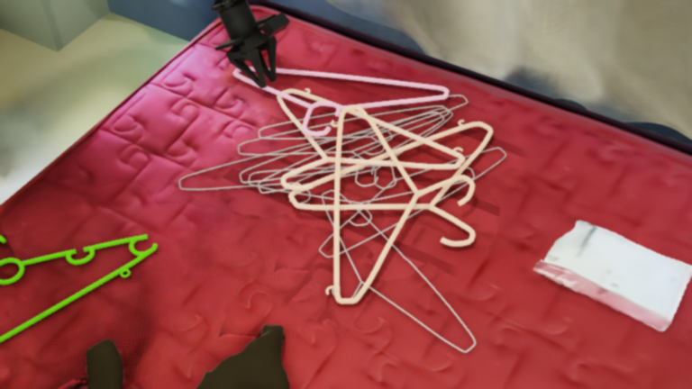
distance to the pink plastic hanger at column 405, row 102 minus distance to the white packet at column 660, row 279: 25 cm
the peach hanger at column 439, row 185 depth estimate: 150 cm
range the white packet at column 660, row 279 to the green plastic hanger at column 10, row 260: 100 cm
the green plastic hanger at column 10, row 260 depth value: 145 cm
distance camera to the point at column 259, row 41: 165 cm
